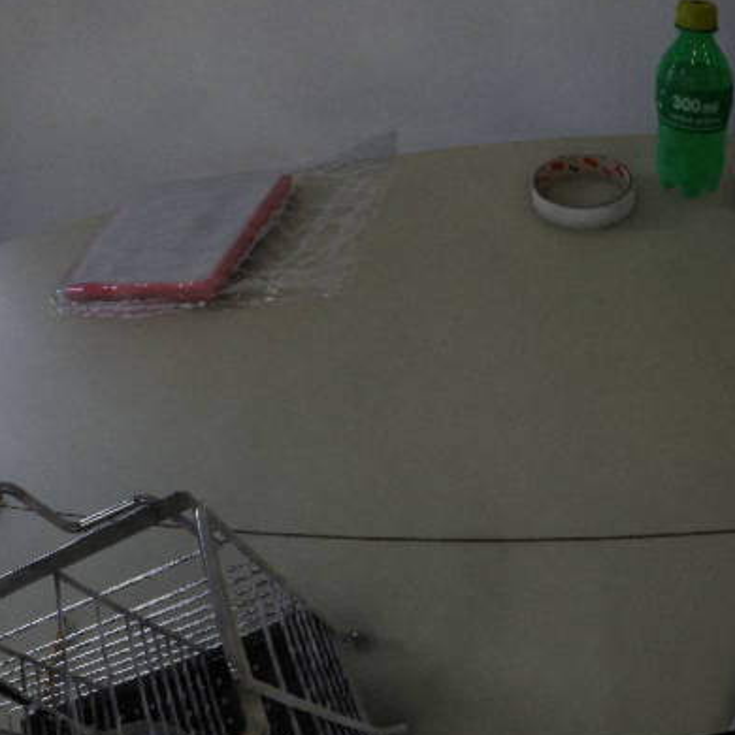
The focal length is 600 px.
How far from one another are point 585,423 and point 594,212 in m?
0.182

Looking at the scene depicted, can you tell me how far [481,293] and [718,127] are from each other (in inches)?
8.75

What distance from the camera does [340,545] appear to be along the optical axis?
0.318 metres

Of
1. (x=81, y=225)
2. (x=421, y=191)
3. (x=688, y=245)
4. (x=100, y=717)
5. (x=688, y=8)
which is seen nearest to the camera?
(x=100, y=717)

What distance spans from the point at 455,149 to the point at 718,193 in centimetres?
25.3

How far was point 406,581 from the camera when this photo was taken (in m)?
0.293

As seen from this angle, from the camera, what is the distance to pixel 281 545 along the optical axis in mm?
328

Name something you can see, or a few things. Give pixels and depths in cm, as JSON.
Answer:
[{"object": "green bottle", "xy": [709, 83], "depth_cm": 33.5}, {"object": "wire basket", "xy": [244, 703], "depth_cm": 13.2}, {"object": "plastic package", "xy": [277, 253], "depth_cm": 49.3}]

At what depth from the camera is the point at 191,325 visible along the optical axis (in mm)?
484

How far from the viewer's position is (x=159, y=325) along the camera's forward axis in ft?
1.636

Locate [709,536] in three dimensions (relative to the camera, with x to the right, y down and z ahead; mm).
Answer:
(171, 86, 256)

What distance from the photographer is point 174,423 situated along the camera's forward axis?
0.416 meters

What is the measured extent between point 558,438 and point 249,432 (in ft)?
0.650

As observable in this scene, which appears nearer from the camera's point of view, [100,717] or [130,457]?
[100,717]

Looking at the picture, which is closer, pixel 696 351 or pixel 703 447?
pixel 703 447

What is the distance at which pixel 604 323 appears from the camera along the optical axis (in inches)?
14.32

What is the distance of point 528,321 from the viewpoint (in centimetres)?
38.3

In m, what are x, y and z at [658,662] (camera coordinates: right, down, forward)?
(0.131, 0.137, 0.227)
